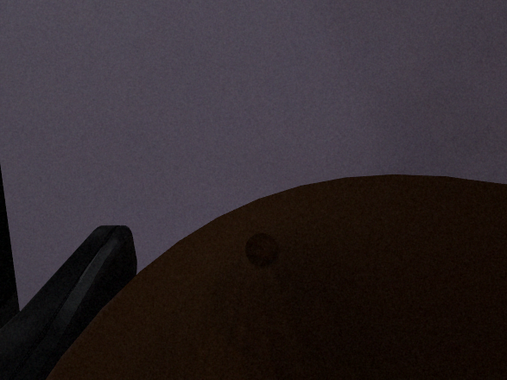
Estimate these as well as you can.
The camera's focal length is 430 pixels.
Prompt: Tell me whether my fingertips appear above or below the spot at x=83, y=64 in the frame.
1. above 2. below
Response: 2

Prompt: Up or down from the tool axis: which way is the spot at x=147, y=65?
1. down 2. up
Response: 1

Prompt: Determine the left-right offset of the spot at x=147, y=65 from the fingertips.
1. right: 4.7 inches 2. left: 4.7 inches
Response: 2

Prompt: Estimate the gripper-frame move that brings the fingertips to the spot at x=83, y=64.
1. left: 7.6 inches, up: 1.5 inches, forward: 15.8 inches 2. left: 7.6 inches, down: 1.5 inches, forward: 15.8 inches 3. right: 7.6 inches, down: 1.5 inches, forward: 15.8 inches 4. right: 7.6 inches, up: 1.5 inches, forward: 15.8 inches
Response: 2

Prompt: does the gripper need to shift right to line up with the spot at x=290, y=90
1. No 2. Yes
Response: 2

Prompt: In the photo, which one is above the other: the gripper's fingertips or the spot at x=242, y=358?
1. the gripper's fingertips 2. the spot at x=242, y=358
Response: 1

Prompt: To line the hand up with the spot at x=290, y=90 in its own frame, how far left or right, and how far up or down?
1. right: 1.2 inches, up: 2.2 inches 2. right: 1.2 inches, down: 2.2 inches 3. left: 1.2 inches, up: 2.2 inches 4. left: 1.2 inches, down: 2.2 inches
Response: 2

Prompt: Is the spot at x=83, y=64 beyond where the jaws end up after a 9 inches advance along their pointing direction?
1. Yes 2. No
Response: 1

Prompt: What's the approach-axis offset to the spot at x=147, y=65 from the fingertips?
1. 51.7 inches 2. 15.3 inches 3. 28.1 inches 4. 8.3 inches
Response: 2

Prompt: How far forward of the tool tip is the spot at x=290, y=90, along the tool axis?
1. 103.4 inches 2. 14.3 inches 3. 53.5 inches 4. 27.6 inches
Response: 2

